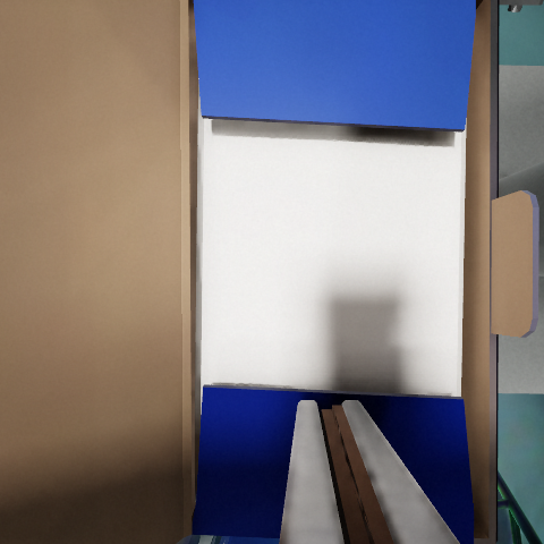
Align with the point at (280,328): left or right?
left

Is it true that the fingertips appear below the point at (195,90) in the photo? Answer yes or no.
Yes.

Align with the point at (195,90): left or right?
left

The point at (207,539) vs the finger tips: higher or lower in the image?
Lower.

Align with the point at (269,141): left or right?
left

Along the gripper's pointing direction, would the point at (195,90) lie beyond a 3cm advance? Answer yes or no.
No.

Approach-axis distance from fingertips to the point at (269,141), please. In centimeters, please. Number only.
1.3

